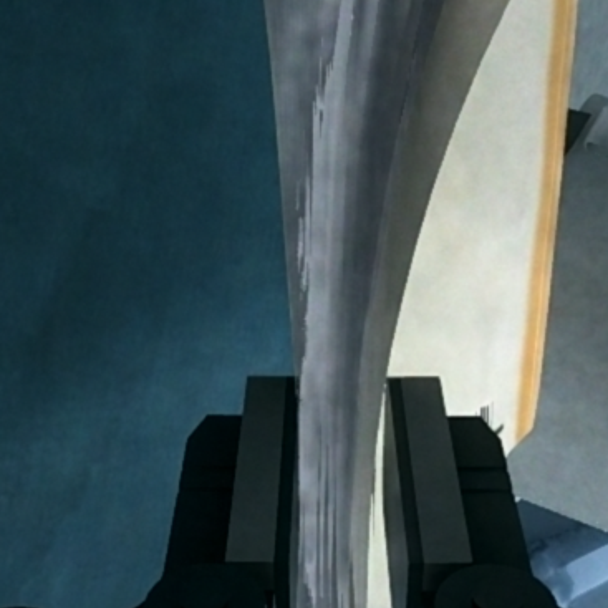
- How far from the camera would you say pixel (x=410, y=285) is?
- 22.5 centimeters
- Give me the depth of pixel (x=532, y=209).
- 26.6 centimeters
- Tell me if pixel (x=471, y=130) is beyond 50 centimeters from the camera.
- nope
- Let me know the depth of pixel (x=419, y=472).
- 13.3 centimeters
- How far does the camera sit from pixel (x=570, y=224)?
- 45.2 centimeters
